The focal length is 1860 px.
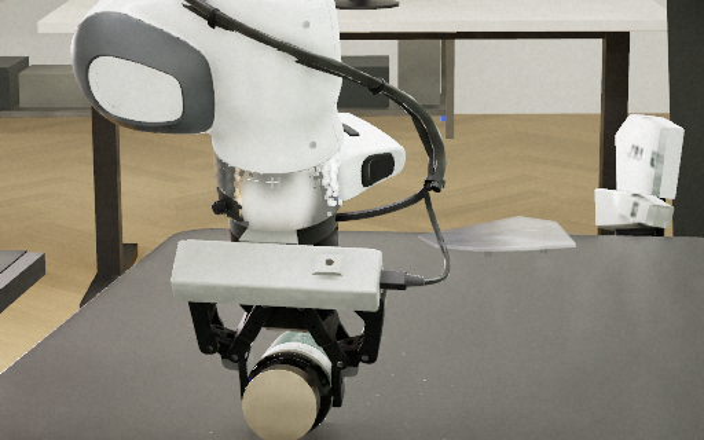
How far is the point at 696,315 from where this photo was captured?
1.734 metres

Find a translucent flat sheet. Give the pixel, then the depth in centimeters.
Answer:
(534,235), 201.5 centimeters

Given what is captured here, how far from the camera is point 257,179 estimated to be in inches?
47.69

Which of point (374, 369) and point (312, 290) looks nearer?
point (312, 290)

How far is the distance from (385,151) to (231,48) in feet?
0.506

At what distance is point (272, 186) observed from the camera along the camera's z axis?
1.212 metres

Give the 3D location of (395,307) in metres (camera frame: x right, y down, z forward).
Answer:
(0.041, 0.083, 1.766)

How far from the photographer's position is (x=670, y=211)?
7.584 ft

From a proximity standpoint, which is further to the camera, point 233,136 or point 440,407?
point 440,407

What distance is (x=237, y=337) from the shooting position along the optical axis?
1326 mm

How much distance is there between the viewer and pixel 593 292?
71.59 inches

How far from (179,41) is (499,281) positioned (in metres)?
0.750

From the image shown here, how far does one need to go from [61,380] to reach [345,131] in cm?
40.8

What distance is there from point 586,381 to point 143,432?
0.374m

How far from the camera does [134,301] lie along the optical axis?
1.790 m

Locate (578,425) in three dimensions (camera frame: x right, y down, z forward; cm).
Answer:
(17.4, 15.8, 142.7)

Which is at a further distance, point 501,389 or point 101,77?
point 501,389

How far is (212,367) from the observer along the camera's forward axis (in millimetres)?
1578
